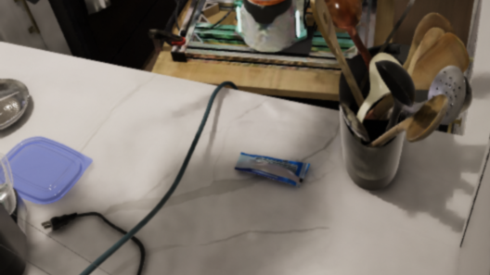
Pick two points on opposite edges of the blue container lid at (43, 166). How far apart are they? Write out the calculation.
Real span ≈ 12.2 cm
Edge pixels: (27, 200), (57, 141)
Span in the image = sqrt((57 - 27)^2 + (200 - 141)^2) = 66 px
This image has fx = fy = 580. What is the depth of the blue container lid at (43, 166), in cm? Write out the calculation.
Depth = focal length * real span / span in the image = 580 * 12.2 / 66 = 107.2 cm
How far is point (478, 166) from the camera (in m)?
1.020
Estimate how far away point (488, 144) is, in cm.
73.6
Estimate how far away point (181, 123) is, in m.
1.120
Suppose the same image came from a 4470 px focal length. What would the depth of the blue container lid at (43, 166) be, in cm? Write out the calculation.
Depth = focal length * real span / span in the image = 4470 * 12.2 / 66 = 826.3 cm
